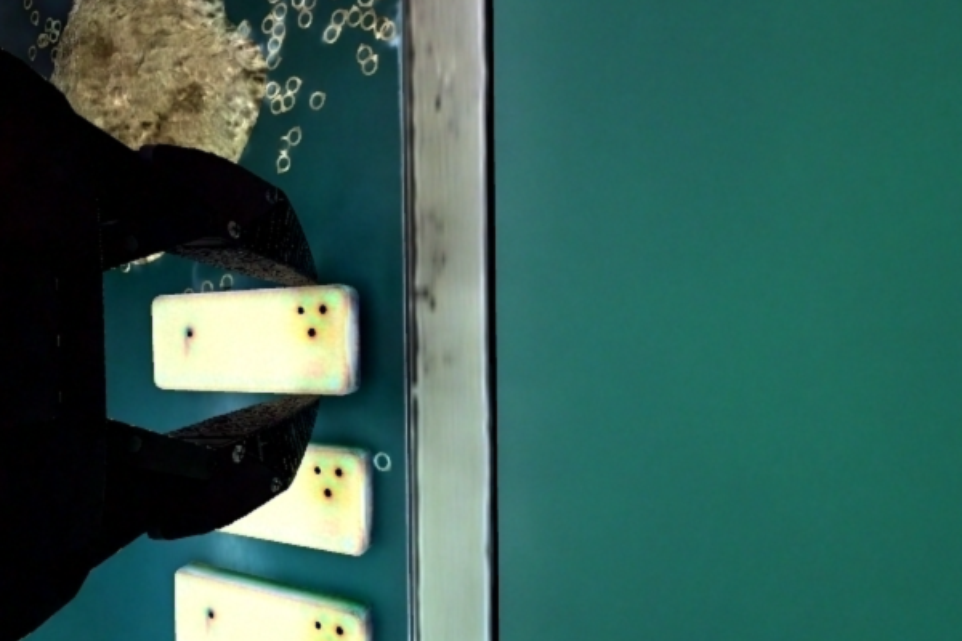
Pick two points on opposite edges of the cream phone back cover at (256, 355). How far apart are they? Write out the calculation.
Physical span ≈ 4.9 cm
Edge pixels: (256, 290), (256, 392)
Span in pixels = 392 - 290 = 102 px
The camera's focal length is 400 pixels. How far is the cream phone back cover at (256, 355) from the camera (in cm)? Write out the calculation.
Depth = focal length * physical span / span in pixels = 400 * 4.9 / 102 = 19.2 cm
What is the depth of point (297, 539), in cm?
19.5
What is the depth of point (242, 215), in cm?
12.2
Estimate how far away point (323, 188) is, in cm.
19.7
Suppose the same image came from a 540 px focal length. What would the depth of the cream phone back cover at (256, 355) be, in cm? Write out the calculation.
Depth = focal length * physical span / span in pixels = 540 * 4.9 / 102 = 25.9 cm
